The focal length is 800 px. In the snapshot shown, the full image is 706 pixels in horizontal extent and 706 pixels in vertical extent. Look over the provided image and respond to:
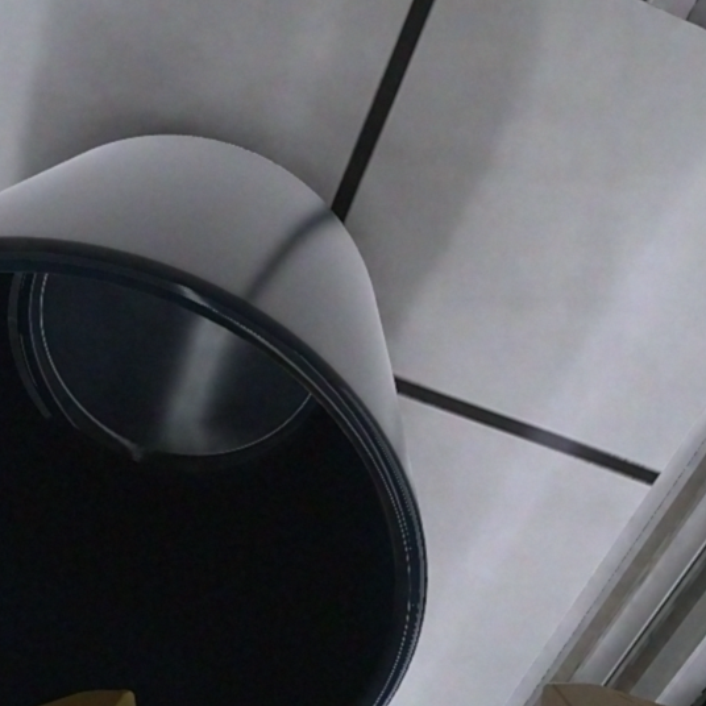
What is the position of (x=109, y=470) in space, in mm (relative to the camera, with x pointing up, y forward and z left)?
(-27, 183, 56)

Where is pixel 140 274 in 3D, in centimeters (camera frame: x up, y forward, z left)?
(0.8, 8.0, 2.1)

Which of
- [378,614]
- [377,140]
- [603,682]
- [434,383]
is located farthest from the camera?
[603,682]

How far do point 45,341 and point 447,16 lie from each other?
0.108 metres

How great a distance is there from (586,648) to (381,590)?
174 mm

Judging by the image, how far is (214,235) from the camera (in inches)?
3.80

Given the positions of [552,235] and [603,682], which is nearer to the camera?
[552,235]

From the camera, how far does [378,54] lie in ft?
0.526

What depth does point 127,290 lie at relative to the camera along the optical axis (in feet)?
0.561

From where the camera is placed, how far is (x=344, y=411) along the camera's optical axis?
0.086 meters

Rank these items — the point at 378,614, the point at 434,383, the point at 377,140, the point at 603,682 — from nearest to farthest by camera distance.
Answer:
the point at 378,614
the point at 377,140
the point at 434,383
the point at 603,682

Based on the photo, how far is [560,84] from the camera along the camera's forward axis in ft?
0.536

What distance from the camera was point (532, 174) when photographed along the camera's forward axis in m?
0.170

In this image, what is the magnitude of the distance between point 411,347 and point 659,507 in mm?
105

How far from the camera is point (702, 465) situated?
0.765 ft

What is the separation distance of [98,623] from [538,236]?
119 mm

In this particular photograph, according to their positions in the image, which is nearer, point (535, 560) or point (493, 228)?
point (493, 228)

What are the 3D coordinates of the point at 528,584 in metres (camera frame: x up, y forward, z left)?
(-0.061, 0.213, -0.046)

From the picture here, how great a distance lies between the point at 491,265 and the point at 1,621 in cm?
12.0

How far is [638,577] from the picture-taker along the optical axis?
241 millimetres

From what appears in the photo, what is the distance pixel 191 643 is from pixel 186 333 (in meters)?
0.066

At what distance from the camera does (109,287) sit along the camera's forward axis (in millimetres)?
171
